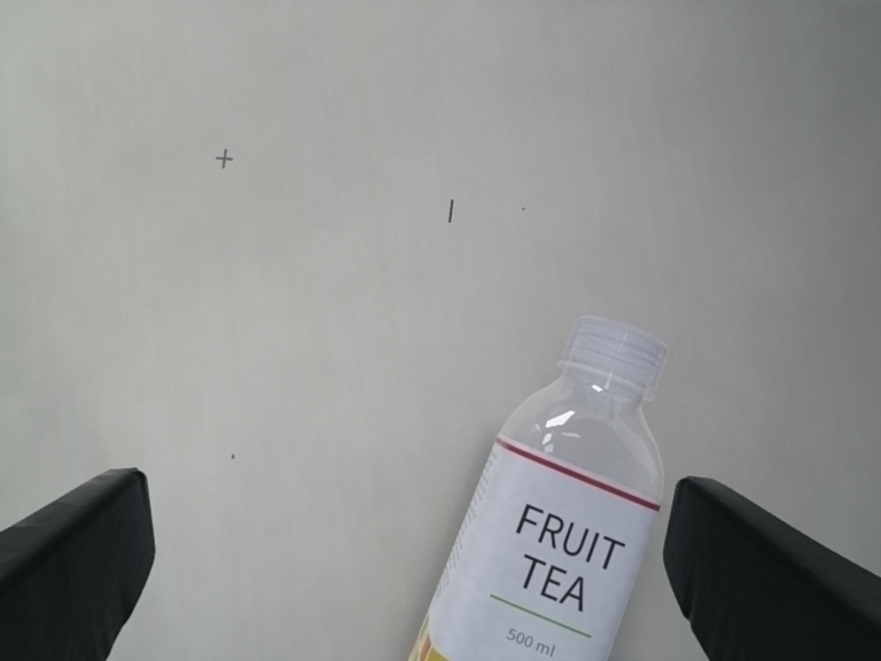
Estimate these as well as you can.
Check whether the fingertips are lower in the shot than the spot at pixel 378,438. Yes.
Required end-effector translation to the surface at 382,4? Left by 1.4 cm / up by 12.2 cm / forward by 23.3 cm.
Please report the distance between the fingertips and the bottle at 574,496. 11.3 cm.
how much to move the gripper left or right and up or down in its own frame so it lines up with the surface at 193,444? Left by 9.9 cm / down by 6.6 cm.
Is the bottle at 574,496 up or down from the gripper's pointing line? Down.
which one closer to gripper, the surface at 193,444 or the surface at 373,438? The surface at 373,438.
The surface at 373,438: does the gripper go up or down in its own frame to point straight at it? Down.
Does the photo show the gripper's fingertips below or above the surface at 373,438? Below.
